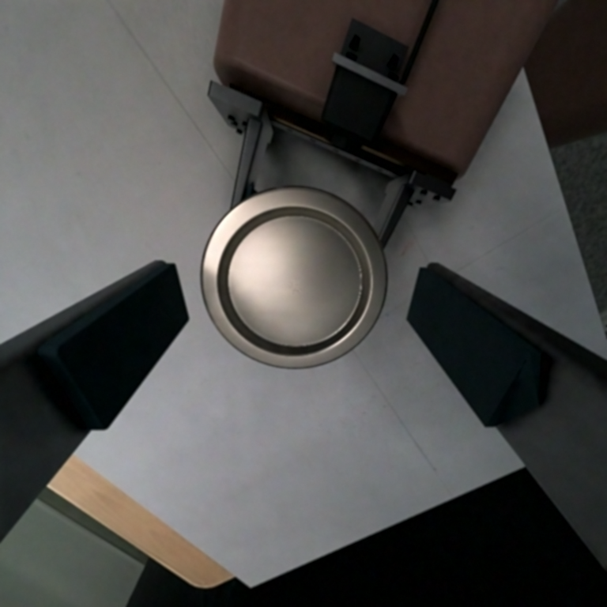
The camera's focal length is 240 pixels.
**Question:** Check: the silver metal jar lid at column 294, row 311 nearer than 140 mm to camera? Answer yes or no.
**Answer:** Yes

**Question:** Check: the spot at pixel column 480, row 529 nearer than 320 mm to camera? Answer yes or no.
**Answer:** No

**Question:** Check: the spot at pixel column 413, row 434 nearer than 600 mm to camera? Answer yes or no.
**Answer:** Yes

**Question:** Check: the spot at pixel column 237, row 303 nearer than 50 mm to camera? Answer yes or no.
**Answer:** No

